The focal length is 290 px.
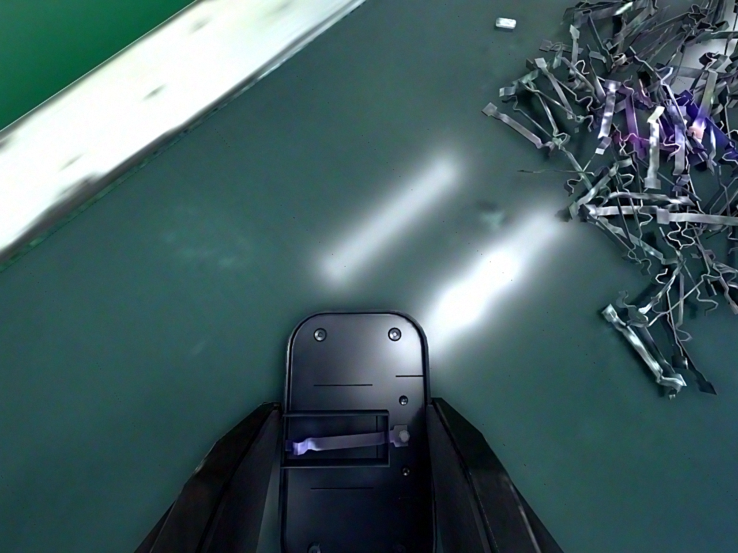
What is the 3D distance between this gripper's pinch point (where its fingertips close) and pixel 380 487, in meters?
0.02

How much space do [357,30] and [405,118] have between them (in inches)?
1.88

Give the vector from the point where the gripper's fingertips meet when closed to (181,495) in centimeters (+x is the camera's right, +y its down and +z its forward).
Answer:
(-2.9, 0.1, -3.5)

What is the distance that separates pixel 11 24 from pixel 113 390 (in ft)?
0.57

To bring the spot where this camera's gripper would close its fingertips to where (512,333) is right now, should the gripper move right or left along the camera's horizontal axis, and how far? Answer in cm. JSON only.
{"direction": "right", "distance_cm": 5.2}

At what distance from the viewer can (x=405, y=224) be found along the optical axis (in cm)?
10.9

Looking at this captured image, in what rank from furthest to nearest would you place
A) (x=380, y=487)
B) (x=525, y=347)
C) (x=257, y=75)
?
1. (x=257, y=75)
2. (x=525, y=347)
3. (x=380, y=487)

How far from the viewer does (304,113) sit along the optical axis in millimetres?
119

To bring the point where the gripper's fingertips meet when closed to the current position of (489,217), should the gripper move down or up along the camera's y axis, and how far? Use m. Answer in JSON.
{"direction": "up", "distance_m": 0.059}

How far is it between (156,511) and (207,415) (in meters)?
0.03

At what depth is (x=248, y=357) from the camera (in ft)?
0.33

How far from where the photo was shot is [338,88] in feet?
0.40

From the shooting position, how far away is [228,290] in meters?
0.10

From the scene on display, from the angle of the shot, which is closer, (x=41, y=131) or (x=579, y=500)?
(x=579, y=500)

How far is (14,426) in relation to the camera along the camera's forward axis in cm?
9.7

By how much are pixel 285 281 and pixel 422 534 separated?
84mm

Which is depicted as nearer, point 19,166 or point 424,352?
point 424,352

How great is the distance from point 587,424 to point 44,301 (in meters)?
0.19

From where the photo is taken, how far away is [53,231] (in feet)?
0.36

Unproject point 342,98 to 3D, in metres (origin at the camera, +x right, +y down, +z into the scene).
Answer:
(-0.011, -0.072, 0.120)

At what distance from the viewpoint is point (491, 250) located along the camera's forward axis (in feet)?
0.35

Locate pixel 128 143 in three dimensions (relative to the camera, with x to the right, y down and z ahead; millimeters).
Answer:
(-93, -51, 114)

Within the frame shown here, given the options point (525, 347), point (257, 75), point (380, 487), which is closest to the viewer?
point (380, 487)

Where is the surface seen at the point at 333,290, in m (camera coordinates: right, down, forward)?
(-0.013, 0.005, 0.105)

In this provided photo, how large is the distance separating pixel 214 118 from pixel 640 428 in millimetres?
189

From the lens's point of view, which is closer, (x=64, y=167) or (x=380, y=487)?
(x=380, y=487)

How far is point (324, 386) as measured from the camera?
0.277 feet
